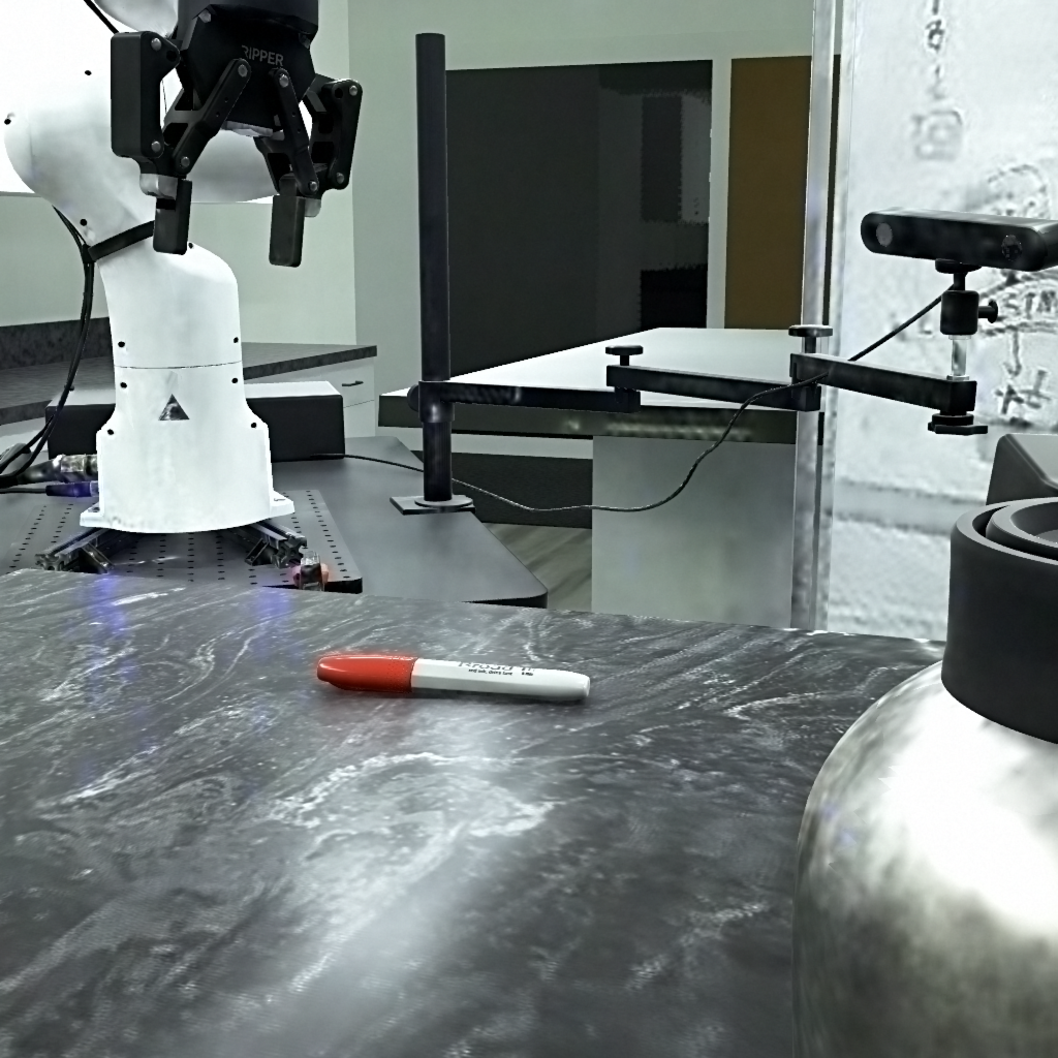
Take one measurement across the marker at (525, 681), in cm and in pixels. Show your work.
Actual size ≈ 8.9 cm
Opposite edges: (411, 675), (589, 685)
Apparent size = √((589 − 411)² + (685 − 675)²) = 178 px
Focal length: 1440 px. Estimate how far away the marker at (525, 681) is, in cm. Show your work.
Depth = focal length × actual size / apparent size = 1440 × 8.9 / 178 = 72.0 cm
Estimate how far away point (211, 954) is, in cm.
46.0
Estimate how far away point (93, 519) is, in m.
1.263
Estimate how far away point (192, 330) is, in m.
1.215
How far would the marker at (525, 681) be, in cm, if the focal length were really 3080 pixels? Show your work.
Depth = focal length × actual size / apparent size = 3080 × 8.9 / 178 = 154.0 cm
